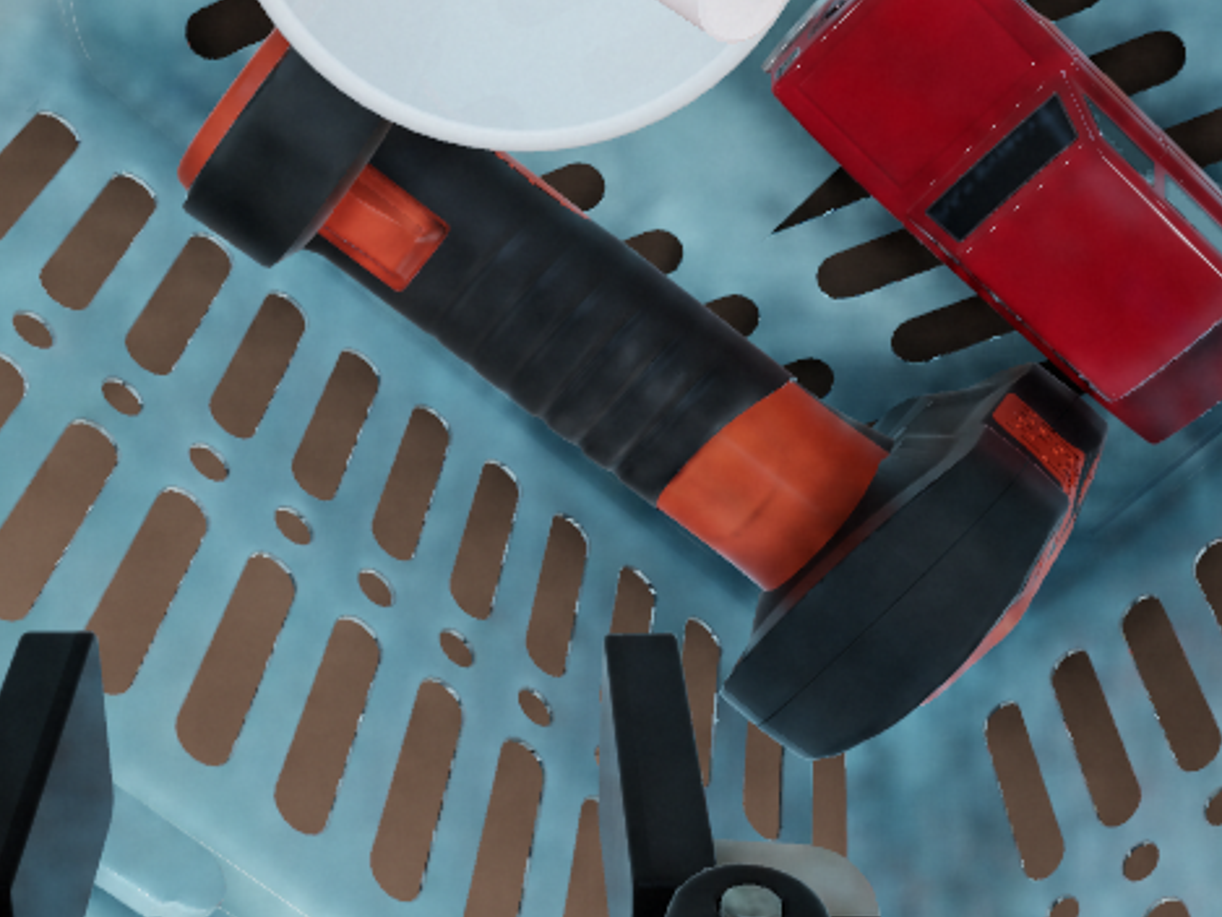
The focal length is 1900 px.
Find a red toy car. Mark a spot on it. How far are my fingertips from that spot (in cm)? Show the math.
Where the fingertips would meet: at (348, 709), depth: about 18.4 cm
Red toy car: at (1202, 264), depth: about 34.2 cm
Forward = object depth - fingertip depth = 34.2 - 18.4 = 15.8 cm
Right of the fingertips: about 14.5 cm
Down from the fingertips: about -6.1 cm
Straight-line distance = sqrt(forward^2 + right^2 + down^2) = sqrt(15.8^2 + 14.5^2 + (-6.1)^2) = 22.3 cm
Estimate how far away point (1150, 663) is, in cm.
43.8
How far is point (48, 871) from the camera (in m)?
0.156
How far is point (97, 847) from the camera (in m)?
0.177
